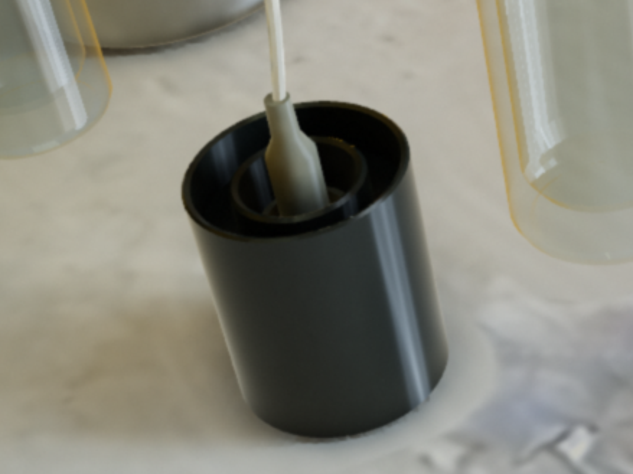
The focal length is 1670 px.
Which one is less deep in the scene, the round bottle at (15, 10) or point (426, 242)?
point (426, 242)
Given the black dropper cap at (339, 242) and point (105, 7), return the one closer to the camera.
black dropper cap at (339, 242)
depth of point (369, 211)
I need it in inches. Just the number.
8.6
